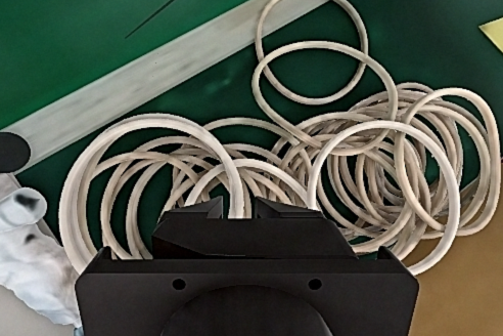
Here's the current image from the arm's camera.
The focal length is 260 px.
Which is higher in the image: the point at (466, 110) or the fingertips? the point at (466, 110)
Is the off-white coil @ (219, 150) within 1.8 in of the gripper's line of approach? yep
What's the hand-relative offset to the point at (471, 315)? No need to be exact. right: 8 in, down: 4 in, forward: 0 in
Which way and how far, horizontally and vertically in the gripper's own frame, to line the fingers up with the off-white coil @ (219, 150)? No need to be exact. left: 1 in, up: 1 in
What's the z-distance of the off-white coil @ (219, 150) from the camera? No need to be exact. 8 in
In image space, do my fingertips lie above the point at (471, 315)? yep
